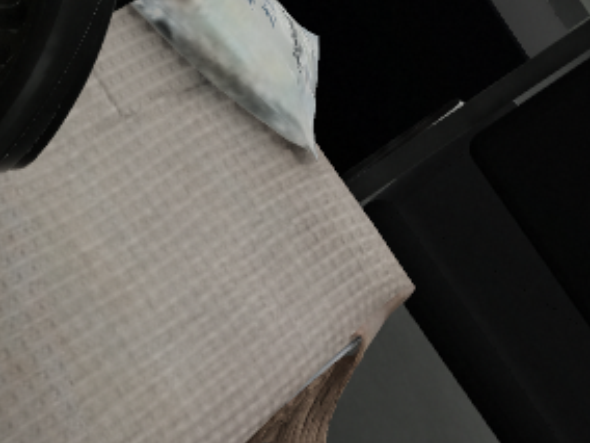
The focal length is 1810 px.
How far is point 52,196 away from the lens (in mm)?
761

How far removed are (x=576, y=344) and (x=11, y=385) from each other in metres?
1.08

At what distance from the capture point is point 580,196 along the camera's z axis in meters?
1.42

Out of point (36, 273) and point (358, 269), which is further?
point (358, 269)

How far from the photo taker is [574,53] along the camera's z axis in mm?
1398

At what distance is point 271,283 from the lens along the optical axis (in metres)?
0.86

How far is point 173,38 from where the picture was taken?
35.18 inches

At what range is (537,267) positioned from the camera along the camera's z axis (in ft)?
5.63

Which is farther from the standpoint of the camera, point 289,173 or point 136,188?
point 289,173

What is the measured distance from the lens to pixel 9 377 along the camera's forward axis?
67.8 cm

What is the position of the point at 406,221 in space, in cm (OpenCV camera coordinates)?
(9.5, 0.0, 155.3)

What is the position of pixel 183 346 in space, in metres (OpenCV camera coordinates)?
(-0.047, 0.053, 0.776)

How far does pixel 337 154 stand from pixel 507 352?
0.80 m

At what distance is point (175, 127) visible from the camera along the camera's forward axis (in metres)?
0.86

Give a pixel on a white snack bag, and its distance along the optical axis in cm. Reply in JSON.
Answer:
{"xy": [271, 84], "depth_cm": 91.1}

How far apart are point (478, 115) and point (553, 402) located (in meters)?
0.29

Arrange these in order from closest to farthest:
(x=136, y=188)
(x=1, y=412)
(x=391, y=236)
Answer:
(x=1, y=412) < (x=136, y=188) < (x=391, y=236)

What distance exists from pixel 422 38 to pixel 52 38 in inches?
73.57
